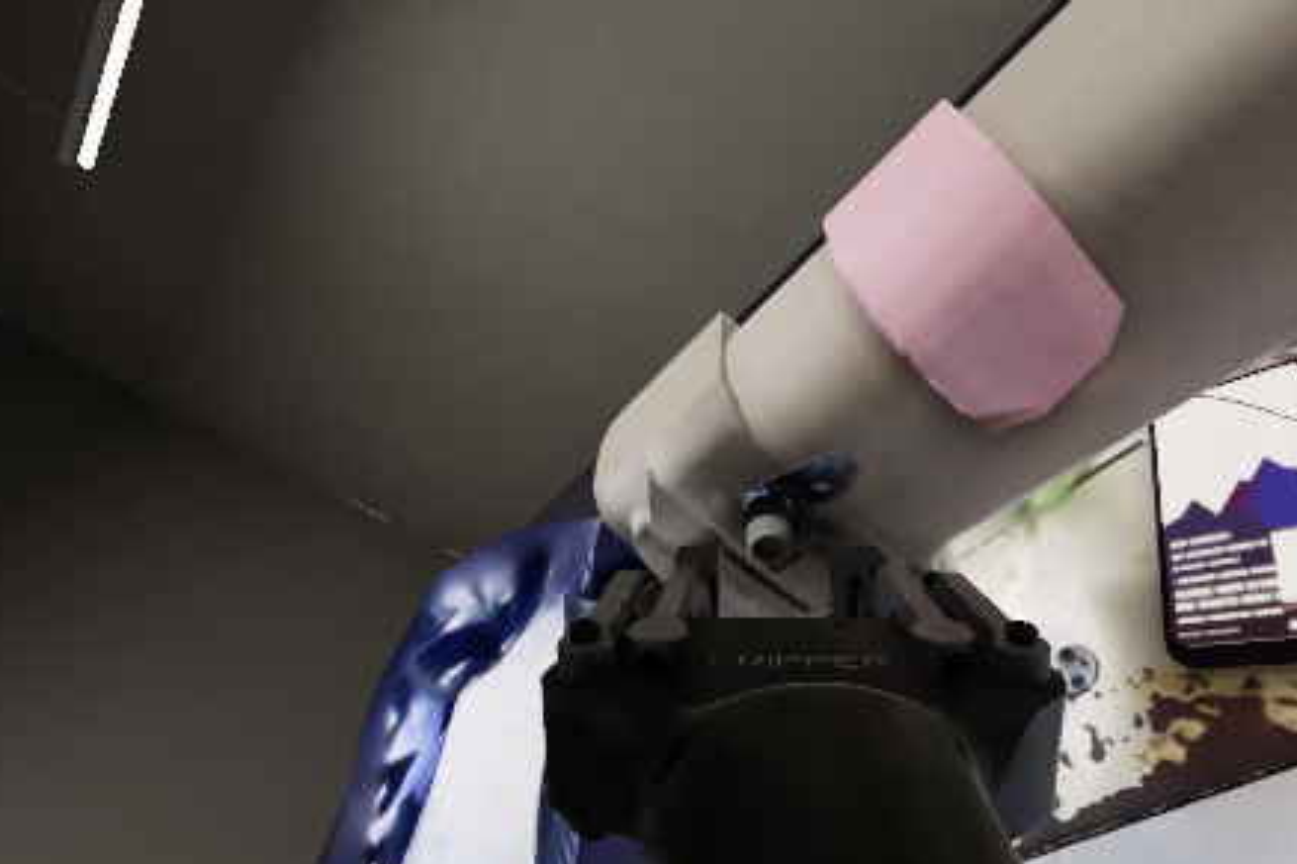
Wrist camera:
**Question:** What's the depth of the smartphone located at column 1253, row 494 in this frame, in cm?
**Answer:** About 32.5 cm from the camera.

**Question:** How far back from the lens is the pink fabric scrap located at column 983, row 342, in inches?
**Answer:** 7.5 in from the camera.

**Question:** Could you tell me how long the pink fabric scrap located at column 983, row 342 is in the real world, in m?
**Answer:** I'd put the pink fabric scrap located at column 983, row 342 at 0.093 m.

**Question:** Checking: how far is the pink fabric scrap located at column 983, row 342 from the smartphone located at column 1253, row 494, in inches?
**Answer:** 9.0 in

